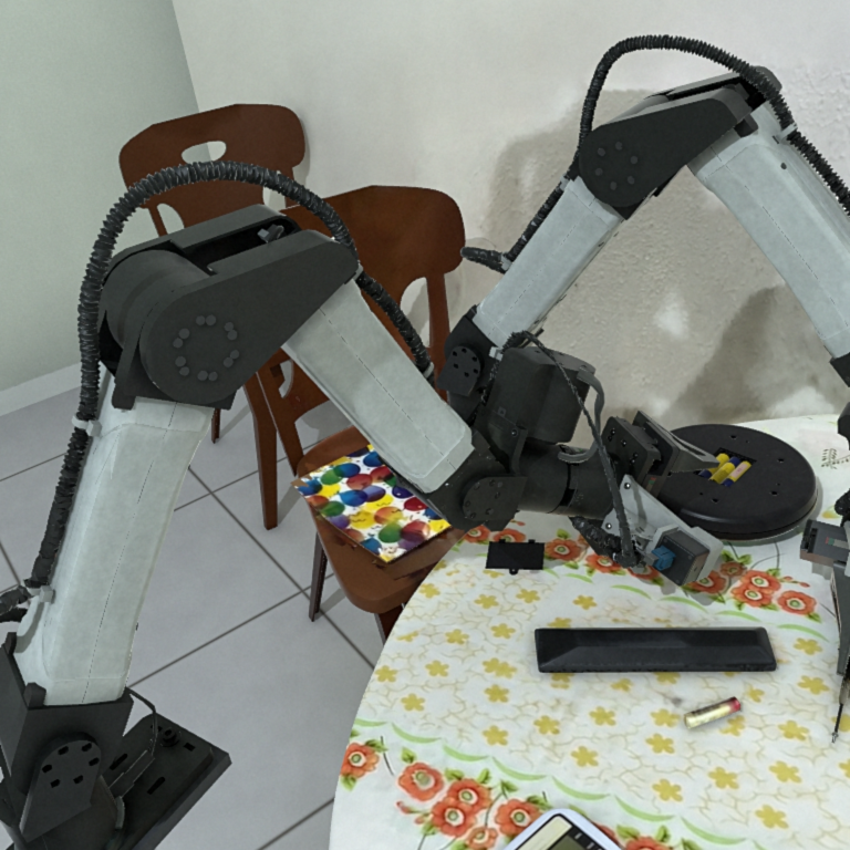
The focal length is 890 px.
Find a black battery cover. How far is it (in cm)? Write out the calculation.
Pixel: (529, 550)
Edge pixels: (486, 557), (544, 557)
Apparent span = 544 - 486 = 58 px
Real span: about 5.1 cm
Depth = focal length * real span / apparent span = 890 * 5.1 / 58 = 78.3 cm
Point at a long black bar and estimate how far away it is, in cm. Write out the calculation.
Pixel: (705, 645)
Edge pixels: (535, 650), (772, 648)
Apparent span = sqrt((772 - 535)^2 + (650 - 648)^2) = 237 px
Real span: about 17.5 cm
Depth = focal length * real span / apparent span = 890 * 17.5 / 237 = 65.7 cm
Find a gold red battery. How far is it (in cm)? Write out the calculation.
Pixel: (707, 712)
Edge pixels: (684, 722), (739, 702)
Apparent span = sqrt((739 - 684)^2 + (722 - 702)^2) = 59 px
Real span: about 4.3 cm
Depth = focal length * real span / apparent span = 890 * 4.3 / 59 = 64.9 cm
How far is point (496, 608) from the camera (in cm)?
75.2
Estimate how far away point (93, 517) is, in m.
0.49
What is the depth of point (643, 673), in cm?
67.7
